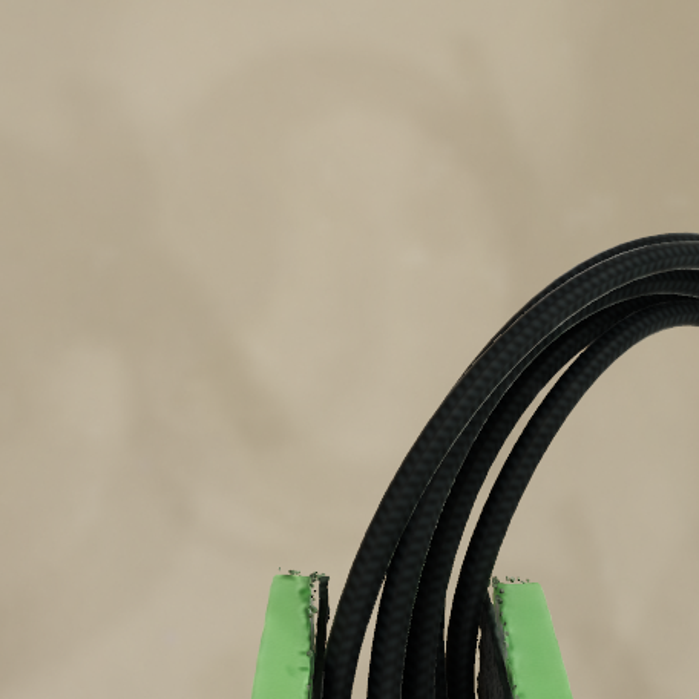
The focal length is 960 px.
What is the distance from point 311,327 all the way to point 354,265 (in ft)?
0.076

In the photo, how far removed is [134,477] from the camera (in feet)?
0.843

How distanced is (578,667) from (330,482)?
110 millimetres

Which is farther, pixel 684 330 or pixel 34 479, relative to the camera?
pixel 684 330

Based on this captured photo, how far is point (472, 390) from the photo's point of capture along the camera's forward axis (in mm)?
134

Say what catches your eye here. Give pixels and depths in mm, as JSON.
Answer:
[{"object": "black coiled usb cable", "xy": [607, 315], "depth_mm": 158}]

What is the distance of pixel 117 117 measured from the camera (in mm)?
258

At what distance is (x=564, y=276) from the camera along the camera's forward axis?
6.00 inches

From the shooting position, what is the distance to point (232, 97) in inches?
10.68

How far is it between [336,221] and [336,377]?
0.046 meters

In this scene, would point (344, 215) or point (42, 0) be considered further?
point (344, 215)

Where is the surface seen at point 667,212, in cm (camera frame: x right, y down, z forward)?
(11.3, -4.9, 33.8)

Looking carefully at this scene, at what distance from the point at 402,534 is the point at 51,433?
143mm

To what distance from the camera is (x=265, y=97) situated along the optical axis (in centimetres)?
27.6

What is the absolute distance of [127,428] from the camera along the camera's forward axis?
257 millimetres

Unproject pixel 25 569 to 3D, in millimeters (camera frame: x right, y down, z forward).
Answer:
(-81, 55, 245)

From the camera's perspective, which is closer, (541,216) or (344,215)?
(344,215)

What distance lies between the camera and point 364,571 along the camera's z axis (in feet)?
0.423
